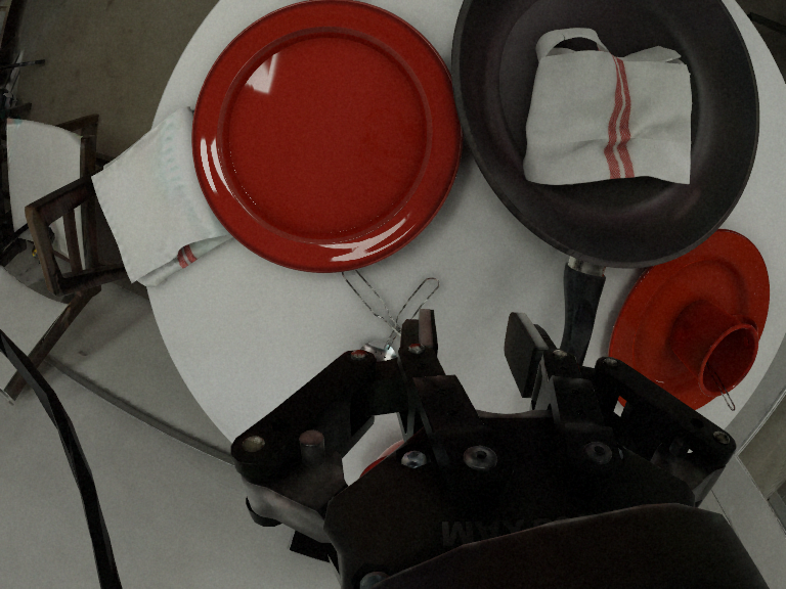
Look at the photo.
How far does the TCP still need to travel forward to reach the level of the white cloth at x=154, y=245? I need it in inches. 7.6 inches
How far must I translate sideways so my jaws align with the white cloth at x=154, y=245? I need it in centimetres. left 31.4 centimetres
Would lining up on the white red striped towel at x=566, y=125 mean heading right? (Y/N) Y
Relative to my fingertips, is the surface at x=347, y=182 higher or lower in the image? higher
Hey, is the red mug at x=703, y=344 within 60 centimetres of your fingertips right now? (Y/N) Y
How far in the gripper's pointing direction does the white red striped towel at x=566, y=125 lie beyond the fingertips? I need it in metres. 0.167 metres
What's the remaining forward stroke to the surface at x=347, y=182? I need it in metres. 0.198 metres
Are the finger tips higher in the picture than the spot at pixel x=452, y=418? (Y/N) Y
